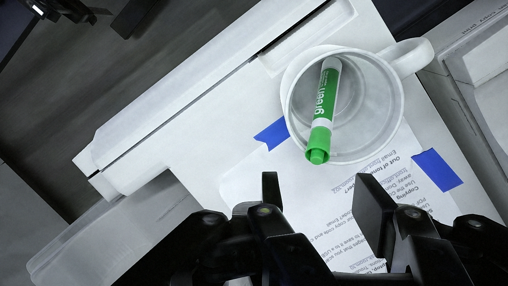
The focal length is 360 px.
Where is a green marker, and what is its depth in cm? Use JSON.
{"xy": [322, 109], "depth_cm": 28.5}
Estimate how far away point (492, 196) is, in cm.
46.2
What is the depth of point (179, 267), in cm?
9.4
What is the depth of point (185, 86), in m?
0.380
